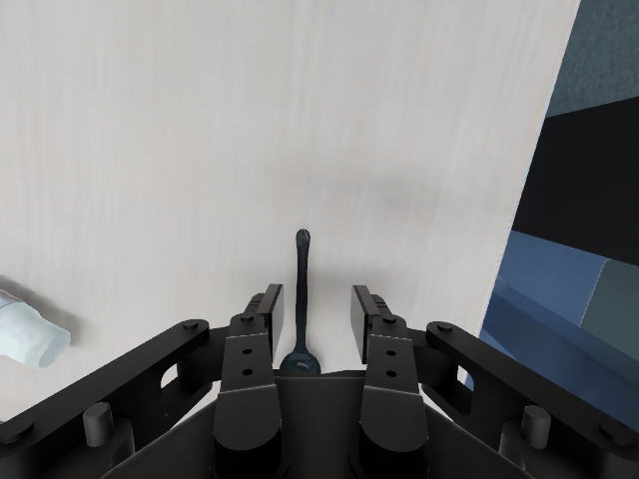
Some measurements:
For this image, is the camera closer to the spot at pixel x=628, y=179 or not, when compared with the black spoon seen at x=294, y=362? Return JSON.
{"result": false}

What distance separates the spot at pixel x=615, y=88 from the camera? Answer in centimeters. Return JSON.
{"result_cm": 83.7}

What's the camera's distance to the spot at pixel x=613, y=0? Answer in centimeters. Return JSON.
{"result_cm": 79.0}

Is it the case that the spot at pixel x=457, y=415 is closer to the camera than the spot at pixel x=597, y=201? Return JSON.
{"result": true}

